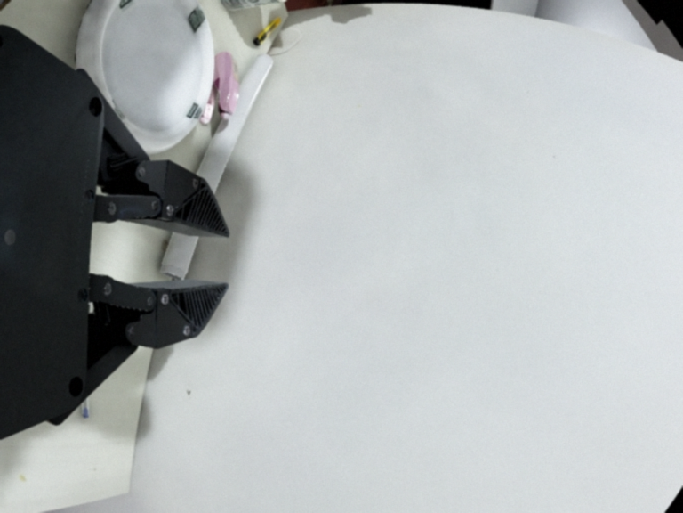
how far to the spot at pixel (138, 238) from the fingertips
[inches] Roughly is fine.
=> 9 inches
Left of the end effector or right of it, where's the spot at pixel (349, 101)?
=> right
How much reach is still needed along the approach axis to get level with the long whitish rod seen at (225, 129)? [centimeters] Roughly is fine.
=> 25 centimeters
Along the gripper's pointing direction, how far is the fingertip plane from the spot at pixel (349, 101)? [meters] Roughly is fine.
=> 0.31 meters
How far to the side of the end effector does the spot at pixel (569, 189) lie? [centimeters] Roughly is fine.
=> 36 centimeters to the right
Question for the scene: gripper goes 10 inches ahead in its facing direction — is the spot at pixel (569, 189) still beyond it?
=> nope
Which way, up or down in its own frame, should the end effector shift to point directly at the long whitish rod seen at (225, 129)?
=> up
